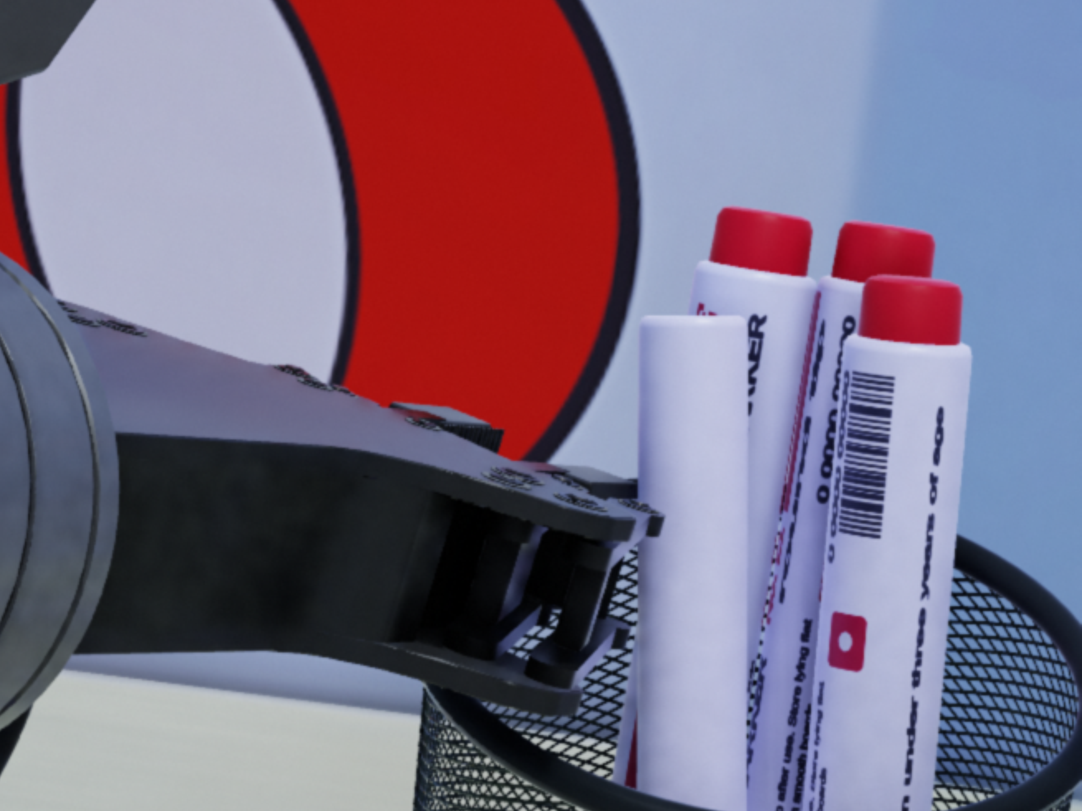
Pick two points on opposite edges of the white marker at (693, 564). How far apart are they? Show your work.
True size ~ 1.4 cm
Edge pixels: (638, 564), (746, 564)
Size in pixels = 746 - 638 = 108 px
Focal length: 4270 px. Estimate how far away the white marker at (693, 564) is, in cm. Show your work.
Depth = focal length * true size / size in pixels = 4270 * 1.4 / 108 = 55.4 cm
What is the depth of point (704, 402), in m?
0.56
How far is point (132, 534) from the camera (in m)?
0.46
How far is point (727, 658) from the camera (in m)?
0.56
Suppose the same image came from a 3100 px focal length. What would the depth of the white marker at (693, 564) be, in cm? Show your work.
Depth = focal length * true size / size in pixels = 3100 * 1.4 / 108 = 40.2 cm
